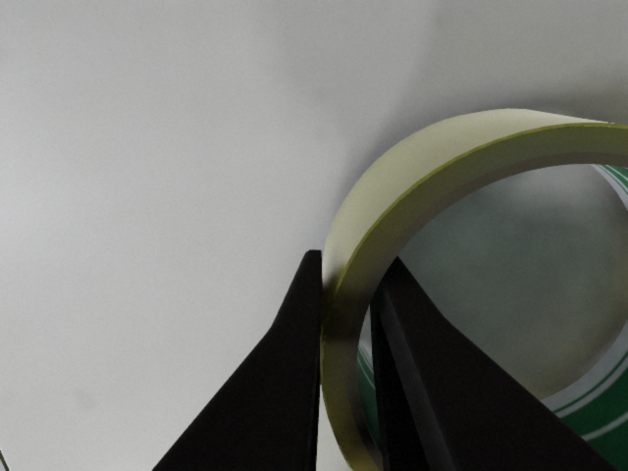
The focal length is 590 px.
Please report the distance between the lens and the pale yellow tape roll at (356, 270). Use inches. Somewhere near 4.2 in.
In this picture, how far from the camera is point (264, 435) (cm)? It's 7.1 cm away.
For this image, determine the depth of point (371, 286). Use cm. Approximately 10.6 cm.
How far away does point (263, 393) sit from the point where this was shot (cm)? Close to 7.8 cm.
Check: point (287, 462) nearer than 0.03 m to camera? no
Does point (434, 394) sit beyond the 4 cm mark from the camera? yes
